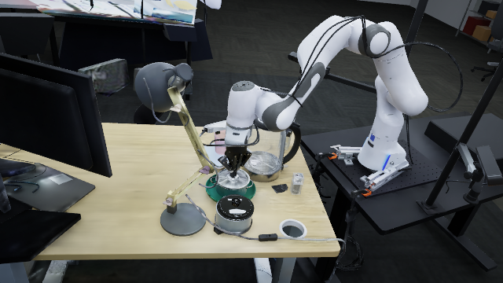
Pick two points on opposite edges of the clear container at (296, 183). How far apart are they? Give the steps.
True size ≈ 8.9 cm
Edges: (294, 194), (299, 172)
Size in the image = √((299 − 294)² + (194 − 172)²) = 23 px
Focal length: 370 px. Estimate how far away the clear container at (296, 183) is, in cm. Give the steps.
Distance = focal length × true size / size in the image = 370 × 8.9 / 23 = 143.2 cm
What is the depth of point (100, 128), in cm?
106.0
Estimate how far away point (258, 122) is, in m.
1.361
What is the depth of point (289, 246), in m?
1.182
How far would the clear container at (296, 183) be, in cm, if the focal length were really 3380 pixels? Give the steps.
Distance = focal length × true size / size in the image = 3380 × 8.9 / 23 = 1307.9 cm
